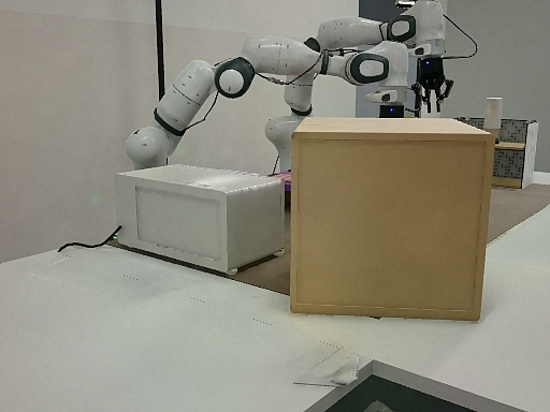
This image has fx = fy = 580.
estimated depth of the white toaster oven at 215,234:
1.2 m.
estimated depth of the point at 131,121:
2.3 m.
estimated depth of the white cylinder at 491,120:
2.3 m.
estimated depth of the wooden drawer cabinet at 393,223:
1.0 m.
estimated depth of the point at 4,277:
1.2 m.
estimated depth of the point at 319,211:
1.0 m.
the point at 135,172-to-point at 216,148 depth gap:
1.3 m.
